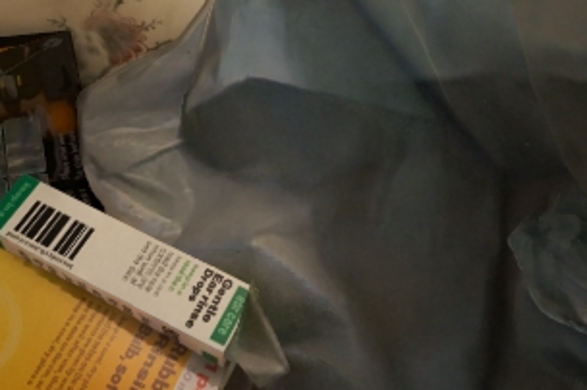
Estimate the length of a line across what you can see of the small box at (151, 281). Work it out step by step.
Real span ≈ 12.0 cm
Edge pixels: (9, 189), (289, 370)
Apparent span = sqrt((289 - 9)^2 + (370 - 189)^2) = 333 px
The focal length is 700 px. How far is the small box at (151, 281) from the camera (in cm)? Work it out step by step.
Distance from the camera = focal length * real span / apparent span = 700 * 12.0 / 333 = 25.2 cm
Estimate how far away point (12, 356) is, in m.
0.230
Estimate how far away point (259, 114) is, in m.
0.280
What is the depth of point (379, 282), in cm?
25.8
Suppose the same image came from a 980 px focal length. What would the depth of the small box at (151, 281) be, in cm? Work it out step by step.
Distance from the camera = focal length * real span / apparent span = 980 * 12.0 / 333 = 35.3 cm
